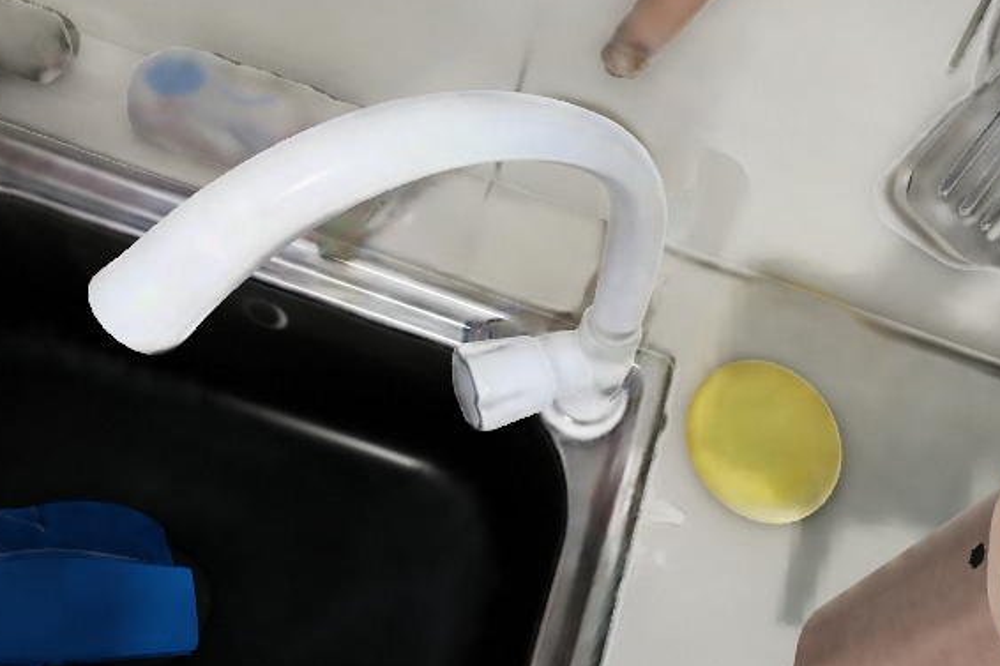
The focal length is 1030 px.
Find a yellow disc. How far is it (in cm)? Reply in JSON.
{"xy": [755, 414], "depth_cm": 57.8}
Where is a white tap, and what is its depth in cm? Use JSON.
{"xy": [594, 405], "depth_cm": 55.5}
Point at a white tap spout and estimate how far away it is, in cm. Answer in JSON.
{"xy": [320, 181], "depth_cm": 27.3}
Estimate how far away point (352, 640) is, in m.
0.617
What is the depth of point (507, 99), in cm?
29.6
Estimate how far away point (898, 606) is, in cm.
22.4
